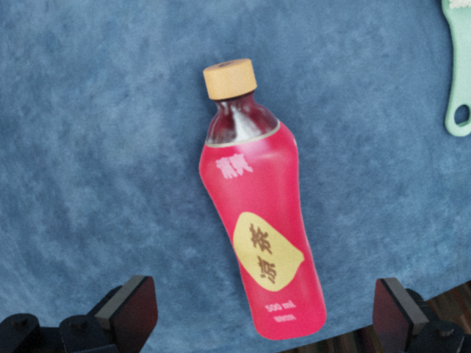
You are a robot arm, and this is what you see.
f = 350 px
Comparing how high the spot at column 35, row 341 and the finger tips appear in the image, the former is lower.
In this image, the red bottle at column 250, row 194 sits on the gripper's left.
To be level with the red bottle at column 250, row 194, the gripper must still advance 8 cm.
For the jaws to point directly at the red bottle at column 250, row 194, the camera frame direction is up.
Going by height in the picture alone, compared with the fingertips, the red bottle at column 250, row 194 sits higher.
